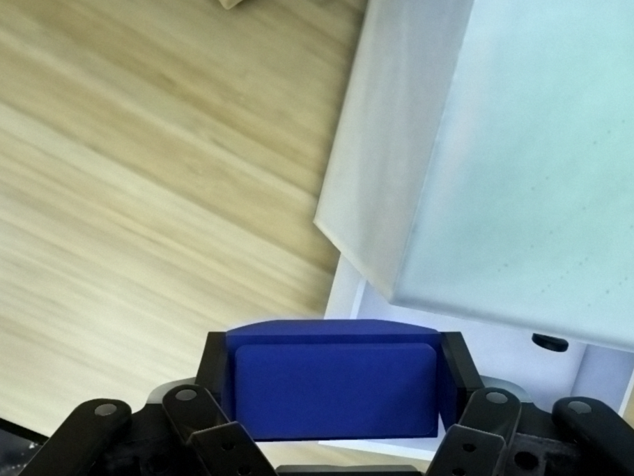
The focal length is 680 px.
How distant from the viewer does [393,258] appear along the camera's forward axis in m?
0.247

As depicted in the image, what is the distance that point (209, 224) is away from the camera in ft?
1.266

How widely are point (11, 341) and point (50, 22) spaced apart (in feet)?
0.579

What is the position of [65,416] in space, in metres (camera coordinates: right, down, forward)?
(-0.148, 0.105, 0.394)

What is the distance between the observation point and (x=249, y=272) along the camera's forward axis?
396 millimetres

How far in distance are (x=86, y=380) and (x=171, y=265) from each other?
0.278ft

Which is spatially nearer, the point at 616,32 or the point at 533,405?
the point at 533,405

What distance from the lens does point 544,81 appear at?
0.234m

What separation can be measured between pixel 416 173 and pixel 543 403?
0.201 metres

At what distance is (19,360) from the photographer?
0.382 m

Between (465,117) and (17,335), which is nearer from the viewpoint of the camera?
(465,117)

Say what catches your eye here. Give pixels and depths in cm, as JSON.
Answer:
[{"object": "dark blue block", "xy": [334, 397], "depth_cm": 19.5}]

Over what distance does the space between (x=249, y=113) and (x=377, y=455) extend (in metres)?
0.231

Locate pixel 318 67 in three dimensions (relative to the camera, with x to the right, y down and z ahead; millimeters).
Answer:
(1, -95, 379)

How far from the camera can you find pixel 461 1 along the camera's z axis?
0.772ft

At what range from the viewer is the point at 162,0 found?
35.7cm

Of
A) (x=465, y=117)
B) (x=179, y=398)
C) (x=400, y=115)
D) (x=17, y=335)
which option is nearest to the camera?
(x=179, y=398)

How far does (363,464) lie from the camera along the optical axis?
43.6 centimetres
